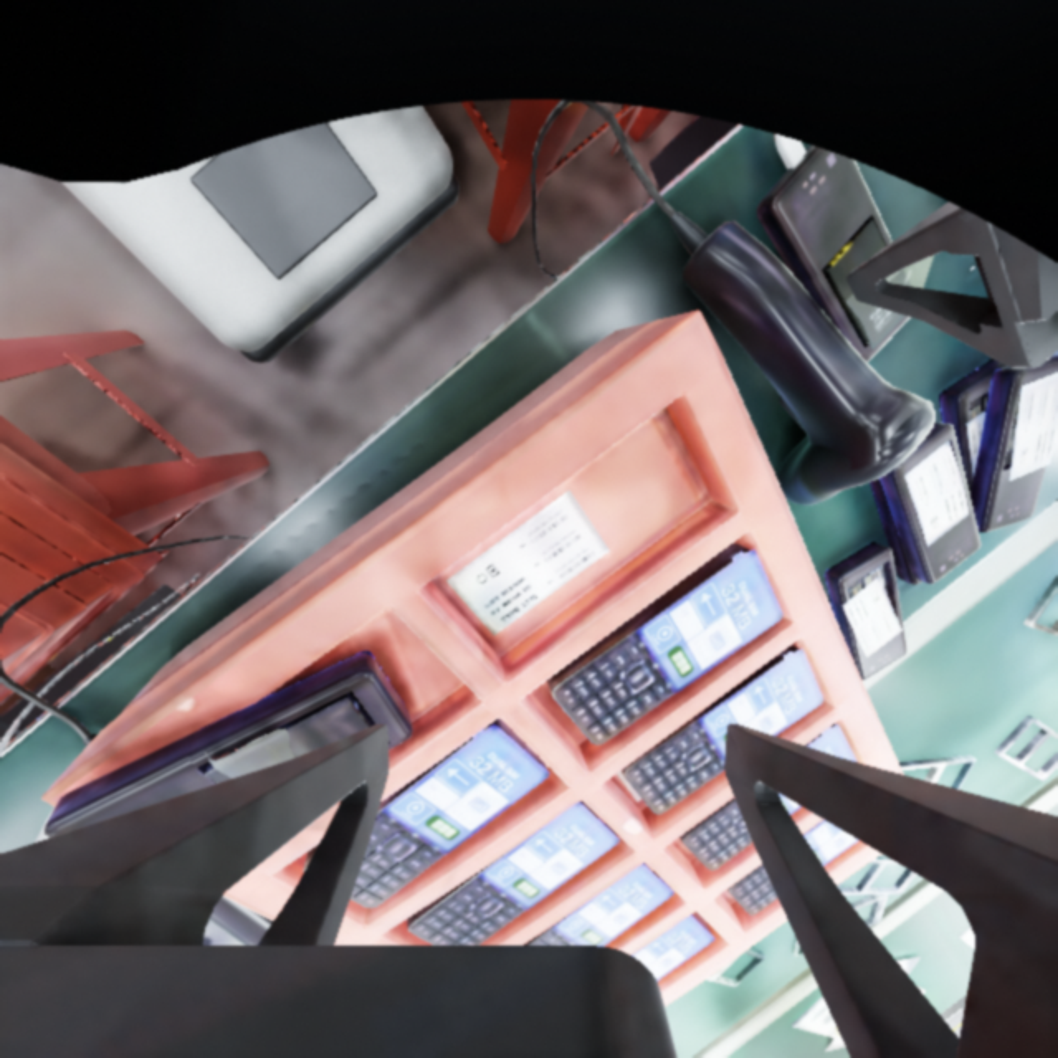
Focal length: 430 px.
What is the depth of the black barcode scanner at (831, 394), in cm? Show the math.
Real span: about 12.7 cm
Edge pixels: (759, 241), (872, 480)
Span in pixels = sqrt((872 - 759)^2 + (480 - 241)^2) = 264 px
Depth = focal length * real span / span in pixels = 430 * 12.7 / 264 = 20.7 cm
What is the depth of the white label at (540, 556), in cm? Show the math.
Real span: about 6.4 cm
Edge pixels: (470, 608), (590, 520)
Span in pixels = sqrt((590 - 470)^2 + (608 - 520)^2) = 149 px
Depth = focal length * real span / span in pixels = 430 * 6.4 / 149 = 18.5 cm
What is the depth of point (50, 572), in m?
0.36
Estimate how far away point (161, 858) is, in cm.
4.7
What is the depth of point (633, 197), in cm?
90.1
